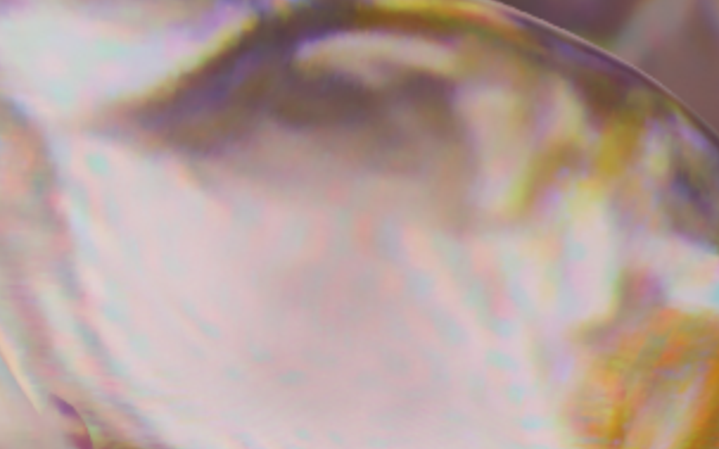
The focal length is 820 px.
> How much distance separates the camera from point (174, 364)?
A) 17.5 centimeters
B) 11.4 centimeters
B)
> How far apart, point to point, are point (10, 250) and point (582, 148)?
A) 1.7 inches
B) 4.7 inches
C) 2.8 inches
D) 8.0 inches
C)
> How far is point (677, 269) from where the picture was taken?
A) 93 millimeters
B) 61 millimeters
A)
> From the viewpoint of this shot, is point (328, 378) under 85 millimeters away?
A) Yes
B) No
B)
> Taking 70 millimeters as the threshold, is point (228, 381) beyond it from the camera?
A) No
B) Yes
B)
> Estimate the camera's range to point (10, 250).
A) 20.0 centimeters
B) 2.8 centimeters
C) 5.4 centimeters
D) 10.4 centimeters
D)
